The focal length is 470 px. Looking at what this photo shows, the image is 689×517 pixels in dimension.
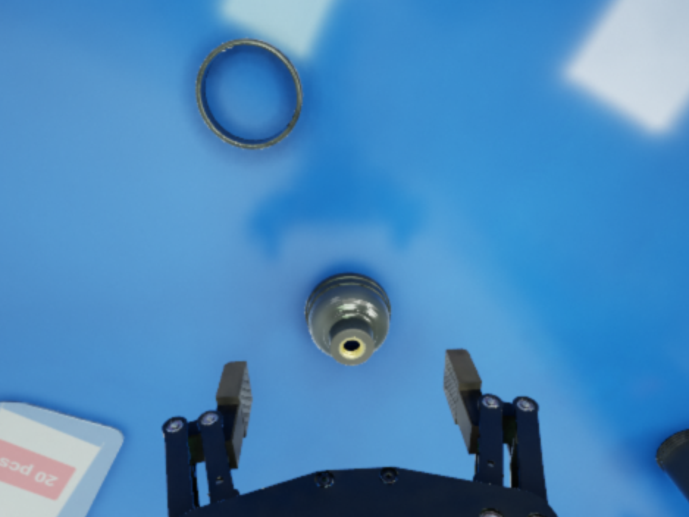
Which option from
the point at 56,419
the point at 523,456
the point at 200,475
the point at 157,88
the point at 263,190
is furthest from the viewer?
the point at 200,475

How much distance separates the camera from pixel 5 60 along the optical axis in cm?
17.5

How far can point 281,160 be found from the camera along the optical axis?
0.649 feet

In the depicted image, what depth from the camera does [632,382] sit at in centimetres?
26.3

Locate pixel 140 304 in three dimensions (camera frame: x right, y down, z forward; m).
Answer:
(-0.098, 0.022, 0.225)

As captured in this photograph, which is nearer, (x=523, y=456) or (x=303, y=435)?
(x=523, y=456)

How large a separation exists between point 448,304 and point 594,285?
7.1 cm

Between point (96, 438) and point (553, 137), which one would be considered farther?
point (96, 438)

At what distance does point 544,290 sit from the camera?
0.233 metres

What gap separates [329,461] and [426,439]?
58 millimetres

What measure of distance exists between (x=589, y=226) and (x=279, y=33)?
0.159 meters

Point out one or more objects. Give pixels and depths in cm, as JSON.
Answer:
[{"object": "black ring", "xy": [265, 143], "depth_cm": 18.5}]

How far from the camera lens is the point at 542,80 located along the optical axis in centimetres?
18.9

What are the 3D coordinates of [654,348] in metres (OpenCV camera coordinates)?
(0.163, 0.048, 0.253)

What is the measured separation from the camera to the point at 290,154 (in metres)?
0.197

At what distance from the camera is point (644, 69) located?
0.623 feet

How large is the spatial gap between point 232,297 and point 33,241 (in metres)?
0.090

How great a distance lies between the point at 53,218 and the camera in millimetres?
203
